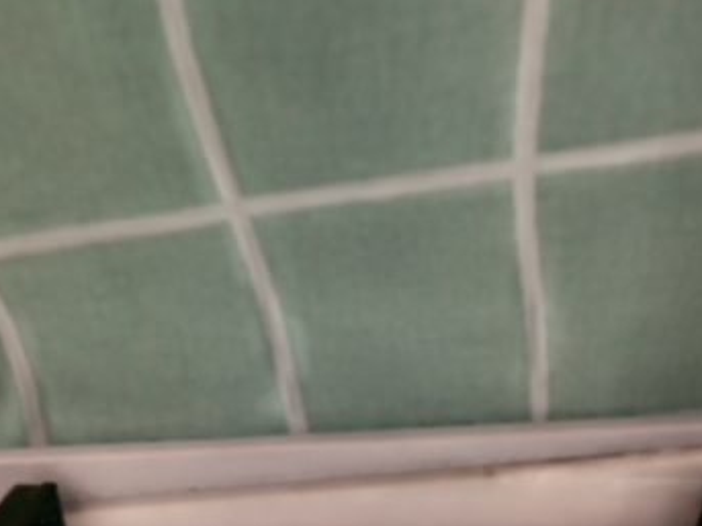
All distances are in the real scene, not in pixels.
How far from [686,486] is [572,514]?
0.059ft

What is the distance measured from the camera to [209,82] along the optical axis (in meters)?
0.087

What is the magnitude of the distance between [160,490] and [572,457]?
65mm

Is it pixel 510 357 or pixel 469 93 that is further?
pixel 510 357

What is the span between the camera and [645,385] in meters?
0.119

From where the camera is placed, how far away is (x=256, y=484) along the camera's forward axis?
0.119 m

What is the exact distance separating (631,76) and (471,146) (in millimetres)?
20

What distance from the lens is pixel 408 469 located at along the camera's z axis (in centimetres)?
12.0

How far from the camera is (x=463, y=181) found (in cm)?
9.7

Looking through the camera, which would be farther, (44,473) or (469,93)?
(44,473)

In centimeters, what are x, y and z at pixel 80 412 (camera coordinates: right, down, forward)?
(-4.1, 2.3, 11.2)

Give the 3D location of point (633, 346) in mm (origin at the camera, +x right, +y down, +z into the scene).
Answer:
(41, 12, 115)

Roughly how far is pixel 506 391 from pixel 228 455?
0.144 feet

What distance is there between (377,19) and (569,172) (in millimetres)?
32

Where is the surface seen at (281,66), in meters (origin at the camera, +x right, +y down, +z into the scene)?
(-0.008, -0.023, 0.087)

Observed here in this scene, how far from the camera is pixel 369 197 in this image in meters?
0.097

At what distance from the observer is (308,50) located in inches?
3.41

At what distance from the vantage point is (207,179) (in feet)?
0.307

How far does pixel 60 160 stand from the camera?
90 mm

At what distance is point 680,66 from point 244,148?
0.052 metres
